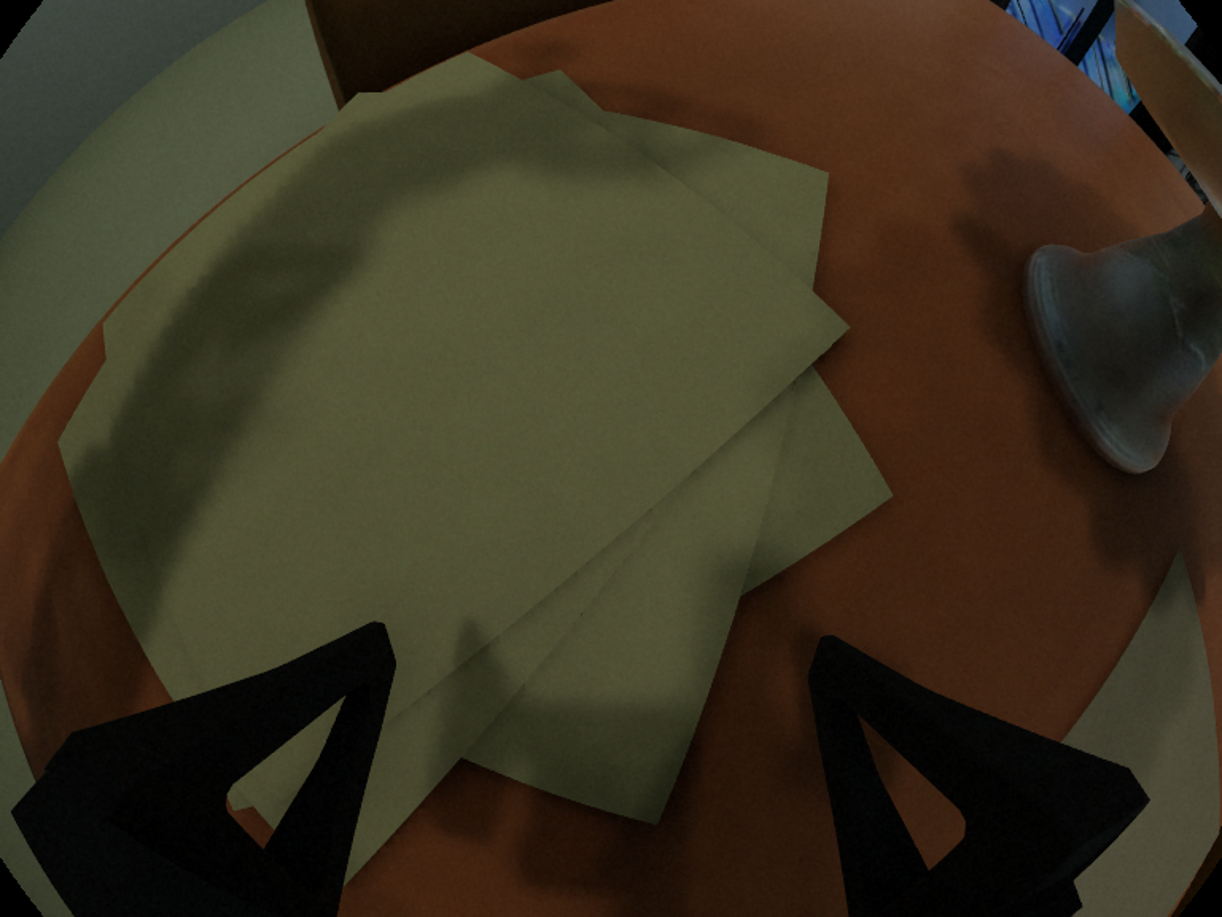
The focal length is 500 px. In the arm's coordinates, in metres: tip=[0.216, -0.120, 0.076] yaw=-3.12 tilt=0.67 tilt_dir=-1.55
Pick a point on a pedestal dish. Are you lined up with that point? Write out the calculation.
Pedestal dish: at (1117, 339)
Spot straight below the gripper: (603, 645)
Error right in the picture ≈ 0.234 m
Error up in the picture ≈ 0.112 m
Picture right, in the arm's axes = (cos(yaw), sin(yaw)) = (cos(-3.12), sin(-3.12)) = (-1.000, -0.022)
Picture up, in the arm's axes = (-sin(yaw), cos(yaw)) = (0.022, -1.000)
Move = error right * picture right + error up * picture up = 0.234 * (-1.000, -0.022) + 0.112 * (0.022, -1.000) = (-0.232, -0.117) m
New position = tip + move = (0.216, -0.120) + (-0.232, -0.117) = (-0.016, -0.237) m
Distance to move = sqrt((-0.232)^2 + (-0.117)^2) = 0.260 m
Lined up (within 0.02 m)? 0.260 >= 0.02, so no
